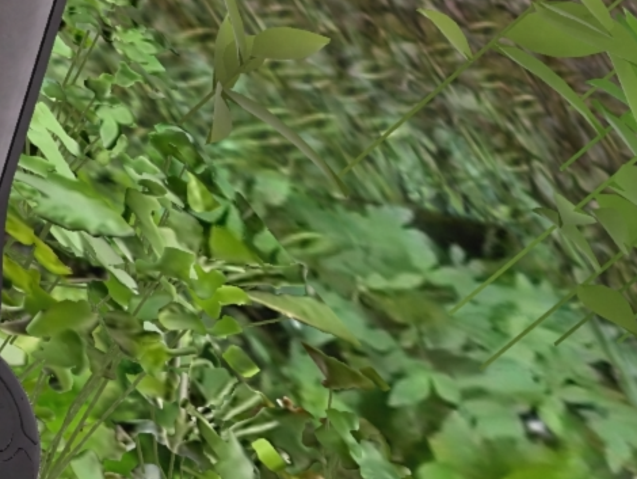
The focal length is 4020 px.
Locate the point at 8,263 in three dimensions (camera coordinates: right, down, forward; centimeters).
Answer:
(-13.8, 1.1, 180.2)

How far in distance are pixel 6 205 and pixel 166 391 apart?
41.5cm

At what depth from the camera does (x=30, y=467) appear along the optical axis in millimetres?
1440

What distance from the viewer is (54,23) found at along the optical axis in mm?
1503

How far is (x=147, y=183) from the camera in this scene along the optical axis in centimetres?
197.3

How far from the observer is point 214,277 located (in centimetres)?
167.2

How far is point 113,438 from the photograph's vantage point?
74.10 inches

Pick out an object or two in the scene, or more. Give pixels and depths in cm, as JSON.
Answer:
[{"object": "weed", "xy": [113, 117], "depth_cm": 191.1}]

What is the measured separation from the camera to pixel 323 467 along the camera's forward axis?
6.831ft

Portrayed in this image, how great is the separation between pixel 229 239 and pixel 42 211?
0.25 meters

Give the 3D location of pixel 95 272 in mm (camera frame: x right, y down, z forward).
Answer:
(-101, 15, 1818)

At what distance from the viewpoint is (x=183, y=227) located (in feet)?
6.58

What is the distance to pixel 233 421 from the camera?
2.11 meters
